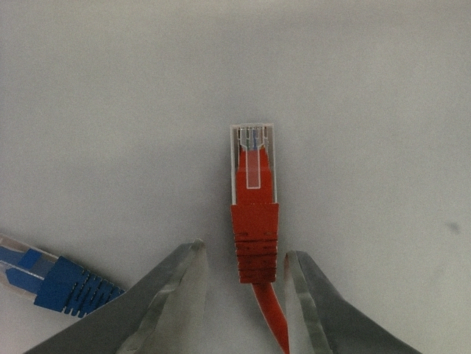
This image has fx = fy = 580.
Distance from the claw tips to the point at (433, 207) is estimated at 6.1 cm.
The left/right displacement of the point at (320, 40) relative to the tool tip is 2.1 cm right.
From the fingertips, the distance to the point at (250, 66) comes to 4.9 cm.
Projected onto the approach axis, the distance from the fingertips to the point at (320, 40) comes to 5.1 cm.
